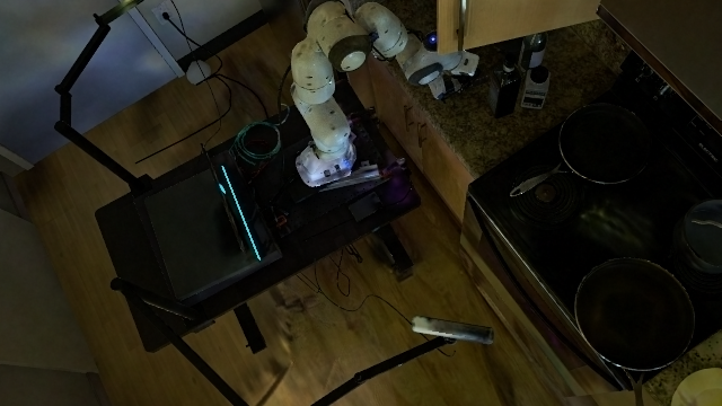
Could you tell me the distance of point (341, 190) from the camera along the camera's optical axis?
2103 millimetres

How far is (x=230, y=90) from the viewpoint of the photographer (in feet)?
10.71

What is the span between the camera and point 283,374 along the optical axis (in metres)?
2.71

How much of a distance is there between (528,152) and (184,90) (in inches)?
84.32

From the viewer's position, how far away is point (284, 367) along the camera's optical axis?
2.73 m

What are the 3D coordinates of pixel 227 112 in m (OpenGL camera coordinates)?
(-0.734, 0.499, -3.221)

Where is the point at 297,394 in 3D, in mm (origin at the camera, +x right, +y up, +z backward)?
(-291, -874, -2679)

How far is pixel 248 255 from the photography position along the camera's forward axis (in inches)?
76.98

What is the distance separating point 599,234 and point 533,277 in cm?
24.0

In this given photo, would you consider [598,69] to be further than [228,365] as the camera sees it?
No

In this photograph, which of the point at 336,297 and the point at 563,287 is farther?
the point at 336,297

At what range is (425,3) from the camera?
219.8 cm

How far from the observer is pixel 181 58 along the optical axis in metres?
3.24

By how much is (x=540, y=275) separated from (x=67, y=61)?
2.41m

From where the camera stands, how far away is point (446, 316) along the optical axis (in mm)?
2712

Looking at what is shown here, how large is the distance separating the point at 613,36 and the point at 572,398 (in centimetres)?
152.2

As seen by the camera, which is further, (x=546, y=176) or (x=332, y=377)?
(x=332, y=377)
